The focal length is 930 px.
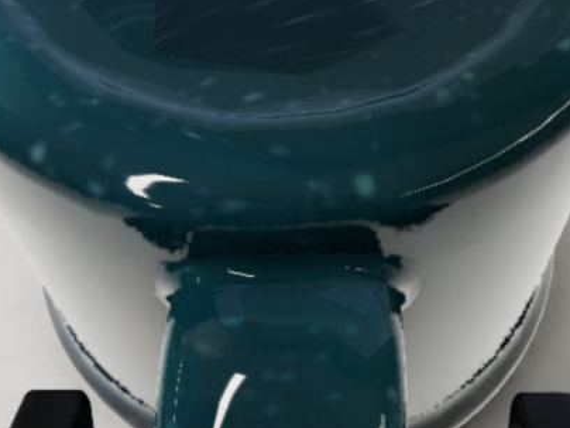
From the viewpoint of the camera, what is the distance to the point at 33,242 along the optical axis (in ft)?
0.380

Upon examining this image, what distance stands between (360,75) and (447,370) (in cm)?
6.2

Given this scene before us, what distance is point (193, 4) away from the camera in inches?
4.15

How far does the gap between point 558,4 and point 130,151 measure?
0.048m

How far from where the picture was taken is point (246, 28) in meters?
0.103

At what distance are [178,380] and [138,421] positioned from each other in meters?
0.080

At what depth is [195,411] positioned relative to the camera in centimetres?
8.8

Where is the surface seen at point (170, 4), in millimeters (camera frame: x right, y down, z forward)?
(-13, -24, 105)

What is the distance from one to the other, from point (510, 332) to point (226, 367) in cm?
8.1

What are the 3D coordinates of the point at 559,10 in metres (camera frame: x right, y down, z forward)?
(0.030, -0.022, 0.099)

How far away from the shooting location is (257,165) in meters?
0.091

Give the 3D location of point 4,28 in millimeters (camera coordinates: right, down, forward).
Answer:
(-30, -20, 101)

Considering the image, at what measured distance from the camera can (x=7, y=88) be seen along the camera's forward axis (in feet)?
0.318

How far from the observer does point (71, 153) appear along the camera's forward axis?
3.66 inches

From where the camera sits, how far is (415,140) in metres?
0.092

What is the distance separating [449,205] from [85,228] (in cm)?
3.8

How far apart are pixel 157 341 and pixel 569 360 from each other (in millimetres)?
90

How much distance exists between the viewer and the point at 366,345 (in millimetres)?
90
